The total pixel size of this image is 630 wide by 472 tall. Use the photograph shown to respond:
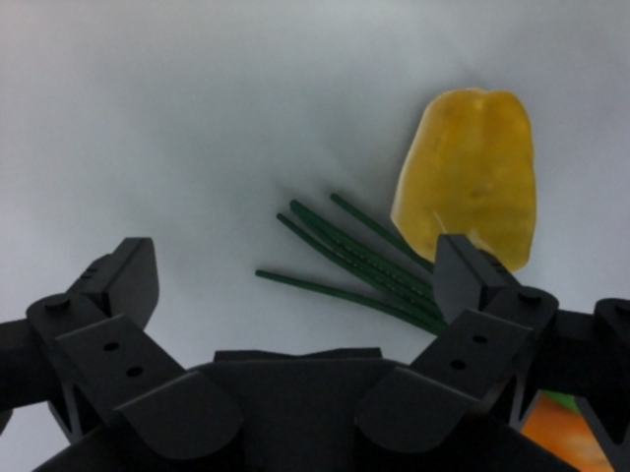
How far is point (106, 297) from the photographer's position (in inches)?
4.42

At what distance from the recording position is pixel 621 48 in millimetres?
268

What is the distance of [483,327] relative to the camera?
0.088 metres

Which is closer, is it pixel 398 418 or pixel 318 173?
pixel 398 418

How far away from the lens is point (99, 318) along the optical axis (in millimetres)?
100

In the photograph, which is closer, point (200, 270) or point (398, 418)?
point (398, 418)

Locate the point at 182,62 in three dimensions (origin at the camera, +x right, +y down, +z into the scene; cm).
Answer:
(-6.9, -9.0, 25.8)

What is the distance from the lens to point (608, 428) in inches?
3.89

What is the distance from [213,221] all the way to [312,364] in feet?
0.707

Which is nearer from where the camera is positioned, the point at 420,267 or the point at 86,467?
the point at 86,467

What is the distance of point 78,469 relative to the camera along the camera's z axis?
0.217 ft

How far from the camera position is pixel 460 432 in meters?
0.064

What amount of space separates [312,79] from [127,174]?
0.116 metres

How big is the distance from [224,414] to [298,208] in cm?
21.6

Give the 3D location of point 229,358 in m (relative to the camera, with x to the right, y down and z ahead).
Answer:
(-0.016, 0.022, 0.091)

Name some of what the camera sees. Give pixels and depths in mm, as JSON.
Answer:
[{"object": "yellow bell pepper", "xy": [481, 144], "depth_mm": 231}, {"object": "green onion", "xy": [302, 212], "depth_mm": 278}]

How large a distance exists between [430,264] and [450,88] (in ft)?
0.335

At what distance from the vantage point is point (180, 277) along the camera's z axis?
0.305m
